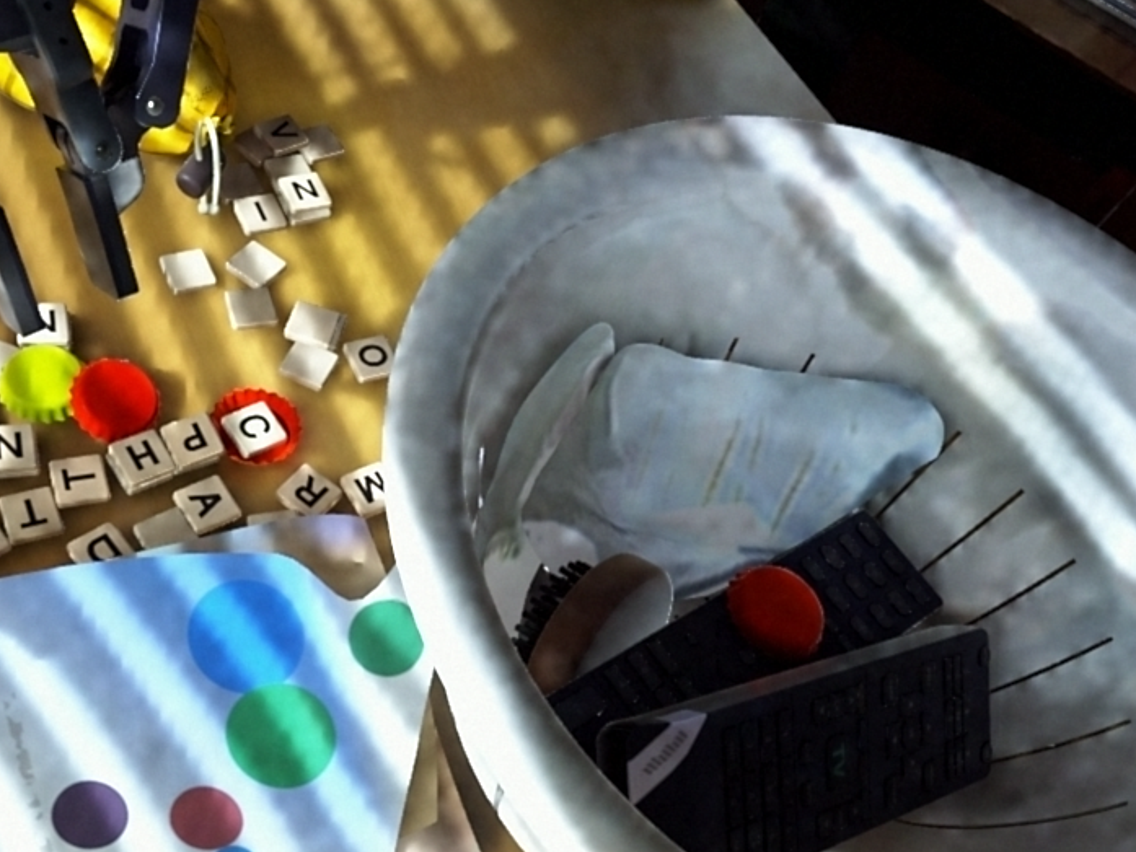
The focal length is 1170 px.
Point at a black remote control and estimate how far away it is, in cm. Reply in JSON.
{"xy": [874, 742], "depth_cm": 34.4}
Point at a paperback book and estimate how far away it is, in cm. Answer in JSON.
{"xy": [72, 813], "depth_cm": 34.2}
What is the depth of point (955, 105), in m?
1.912
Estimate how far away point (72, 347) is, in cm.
45.5
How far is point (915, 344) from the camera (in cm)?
38.2
